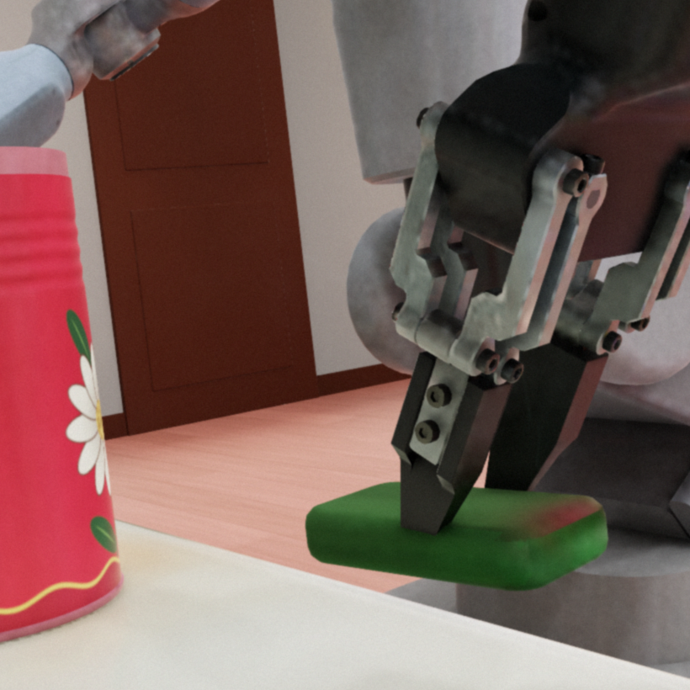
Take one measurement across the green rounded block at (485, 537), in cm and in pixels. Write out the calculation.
Physical size ≈ 8.2 cm
Endpoints: (305, 524), (606, 547)
Size in the image = sqrt((606 - 305)^2 + (547 - 524)^2) = 302 px
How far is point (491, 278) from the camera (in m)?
0.778
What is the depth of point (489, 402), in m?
0.265
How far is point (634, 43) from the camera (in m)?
0.233
